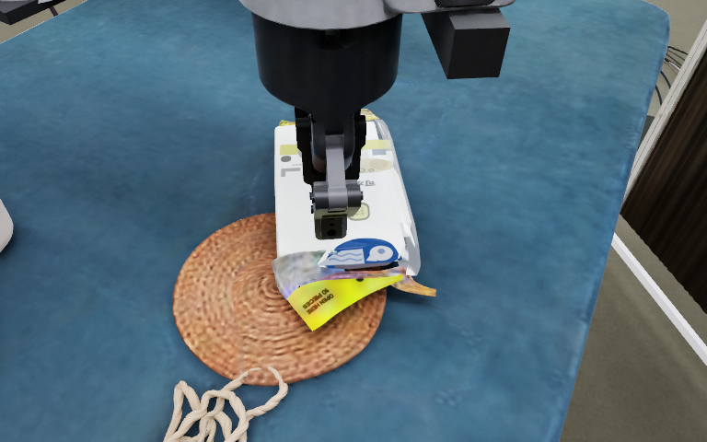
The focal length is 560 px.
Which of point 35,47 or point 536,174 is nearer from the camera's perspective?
point 536,174

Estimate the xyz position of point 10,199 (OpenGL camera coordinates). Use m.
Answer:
(-0.298, 0.019, -0.490)

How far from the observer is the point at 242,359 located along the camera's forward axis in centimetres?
38.3

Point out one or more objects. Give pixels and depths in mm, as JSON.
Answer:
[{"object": "beige twisted rope", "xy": [205, 423], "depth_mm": 348}]

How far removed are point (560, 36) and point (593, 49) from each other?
46 millimetres

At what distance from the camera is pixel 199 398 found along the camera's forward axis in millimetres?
368

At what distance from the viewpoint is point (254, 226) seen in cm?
46.9

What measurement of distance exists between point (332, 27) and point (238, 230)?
0.258 m

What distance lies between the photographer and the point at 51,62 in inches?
25.44

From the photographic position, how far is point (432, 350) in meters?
0.397

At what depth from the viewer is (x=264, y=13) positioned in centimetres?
24.4

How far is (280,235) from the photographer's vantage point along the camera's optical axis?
1.394 ft

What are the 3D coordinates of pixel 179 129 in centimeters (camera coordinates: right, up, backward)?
(-17.5, 9.2, -56.5)

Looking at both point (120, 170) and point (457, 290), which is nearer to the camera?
point (457, 290)

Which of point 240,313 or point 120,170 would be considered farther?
point 120,170

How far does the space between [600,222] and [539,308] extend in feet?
0.388

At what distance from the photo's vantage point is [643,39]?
720mm

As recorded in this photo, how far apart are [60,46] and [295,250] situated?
0.460m
